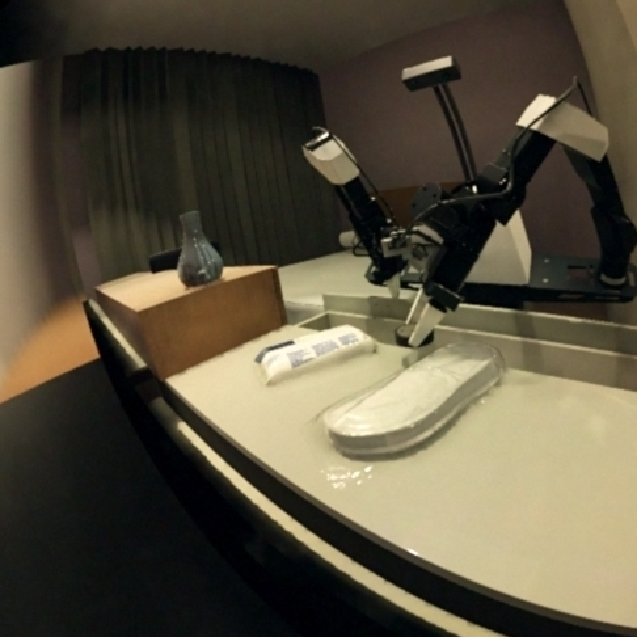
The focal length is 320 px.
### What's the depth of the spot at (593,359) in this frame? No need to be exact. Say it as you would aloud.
Forty-eight centimetres.

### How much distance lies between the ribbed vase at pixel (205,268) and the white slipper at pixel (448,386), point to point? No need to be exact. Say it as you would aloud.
Fifty-one centimetres.

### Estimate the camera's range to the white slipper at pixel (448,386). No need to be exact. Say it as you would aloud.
Thirty-three centimetres.

